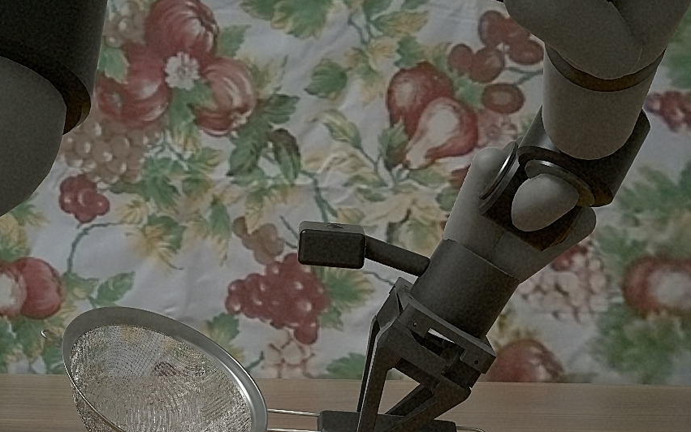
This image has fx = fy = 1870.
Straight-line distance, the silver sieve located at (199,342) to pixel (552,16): 0.5 m.
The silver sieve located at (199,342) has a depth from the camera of 1.2 m.
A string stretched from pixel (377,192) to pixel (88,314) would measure 0.5 m.
